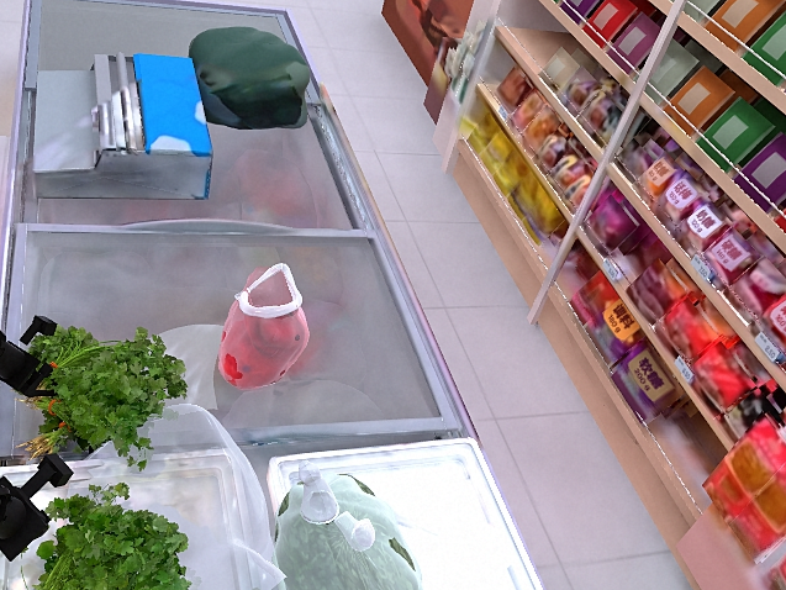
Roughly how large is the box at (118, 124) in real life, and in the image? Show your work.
Actual size ~ 46.2 cm
Endpoints: (34, 124), (207, 126)
Size in the image = sqrt((207 - 34)**2 + (126 - 124)**2) = 173 px
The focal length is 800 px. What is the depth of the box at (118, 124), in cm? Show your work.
Depth = focal length * actual size / size in the image = 800 * 46.2 / 173 = 213.6 cm
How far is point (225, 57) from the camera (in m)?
2.416
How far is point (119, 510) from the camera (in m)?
1.347
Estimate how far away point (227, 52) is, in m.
2.433
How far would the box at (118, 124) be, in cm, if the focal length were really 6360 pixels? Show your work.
Depth = focal length * actual size / size in the image = 6360 * 46.2 / 173 = 1698.5 cm
